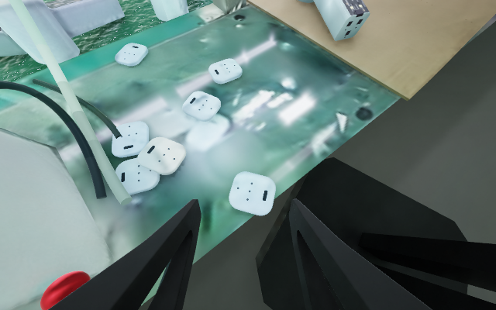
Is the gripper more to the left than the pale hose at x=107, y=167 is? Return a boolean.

False

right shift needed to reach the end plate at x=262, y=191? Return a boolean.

True

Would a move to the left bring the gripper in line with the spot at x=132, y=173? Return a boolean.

True

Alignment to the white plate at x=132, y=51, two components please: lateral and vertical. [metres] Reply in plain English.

0.144 meters to the left and 0.078 meters up to line up with the white plate at x=132, y=51.

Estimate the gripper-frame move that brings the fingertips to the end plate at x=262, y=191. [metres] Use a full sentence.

The gripper should go 0.014 meters to the right, 0.023 meters down and 0.036 meters forward.

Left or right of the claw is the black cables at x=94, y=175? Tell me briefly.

Left, I think.

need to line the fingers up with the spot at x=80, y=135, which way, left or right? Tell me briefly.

Easy: left.

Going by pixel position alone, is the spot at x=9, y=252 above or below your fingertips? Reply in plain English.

The spot at x=9, y=252 appears below the fingertips in the image.

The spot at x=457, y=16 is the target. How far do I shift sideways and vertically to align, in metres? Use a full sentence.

Move 0.304 meters to the right and 0.122 meters up to align with the spot at x=457, y=16.

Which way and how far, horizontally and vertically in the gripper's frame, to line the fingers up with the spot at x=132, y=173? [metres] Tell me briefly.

Move 0.099 meters to the left and 0.014 meters down.

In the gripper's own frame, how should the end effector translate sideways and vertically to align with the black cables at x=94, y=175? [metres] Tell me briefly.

Go 0.123 meters to the left and 0.010 meters down.

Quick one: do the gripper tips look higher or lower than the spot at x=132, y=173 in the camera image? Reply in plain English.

The gripper tips are lower in the camera image.

